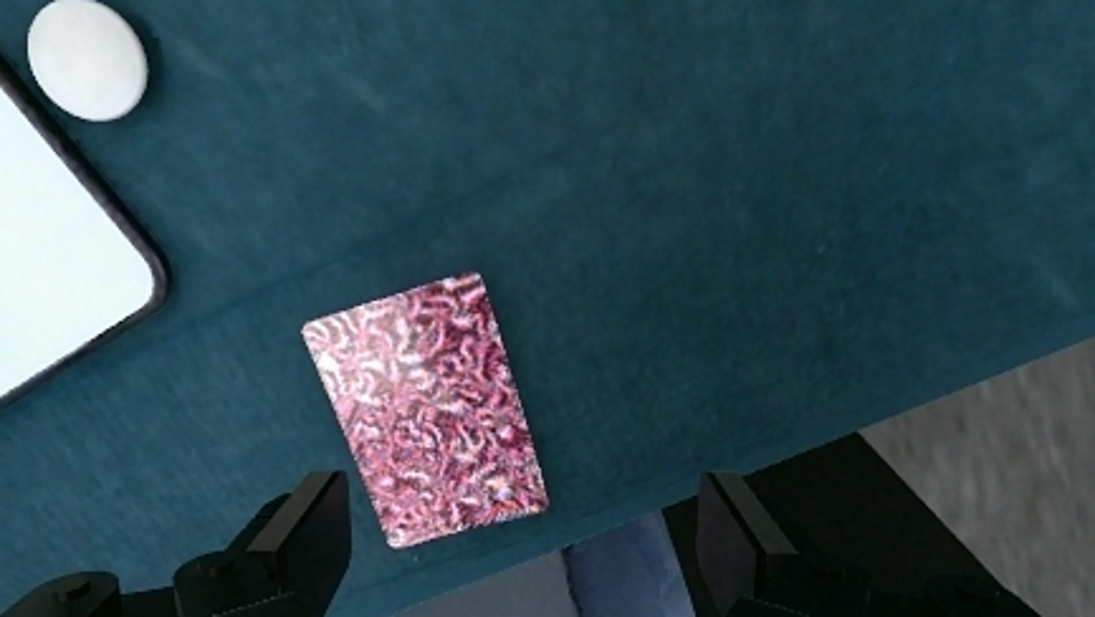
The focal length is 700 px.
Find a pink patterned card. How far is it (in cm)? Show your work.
Pixel: (453, 446)
Endpoints: (349, 440), (515, 388)
Apparent size = sqrt((515 - 349)^2 + (440 - 388)^2) = 174 px
True size ≈ 5.8 cm
Distance from the camera = focal length * true size / apparent size = 700 * 5.8 / 174 = 23.3 cm
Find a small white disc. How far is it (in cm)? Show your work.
Pixel: (97, 49)
Endpoints: (50, 96), (126, 20)
Apparent size = sqrt((126 - 50)^2 + (96 - 20)^2) = 107 px
True size ≈ 2.9 cm
Distance from the camera = focal length * true size / apparent size = 700 * 2.9 / 107 = 19.0 cm
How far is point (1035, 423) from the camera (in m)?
1.067
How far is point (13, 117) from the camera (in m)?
0.193
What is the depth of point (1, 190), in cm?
20.0
